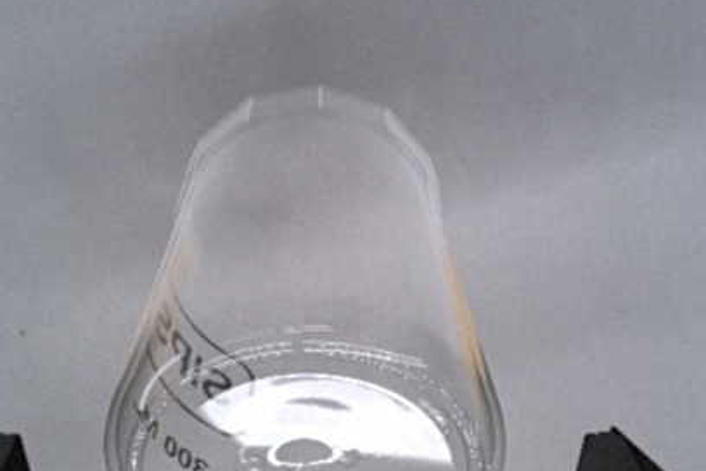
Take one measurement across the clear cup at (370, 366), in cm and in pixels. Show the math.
Actual size ≈ 6.5 cm
Edge pixels: (150, 294), (501, 409)
Size in pixels = √((501 − 150)² + (409 − 294)²) = 369 px
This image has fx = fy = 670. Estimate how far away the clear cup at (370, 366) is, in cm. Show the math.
Depth = focal length × actual size / size in pixels = 670 × 6.5 / 369 = 11.8 cm
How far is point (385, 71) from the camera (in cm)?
18.4
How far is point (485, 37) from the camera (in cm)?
18.0
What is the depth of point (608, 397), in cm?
23.9
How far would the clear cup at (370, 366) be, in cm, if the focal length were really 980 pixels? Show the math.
Depth = focal length × actual size / size in pixels = 980 × 6.5 / 369 = 17.3 cm
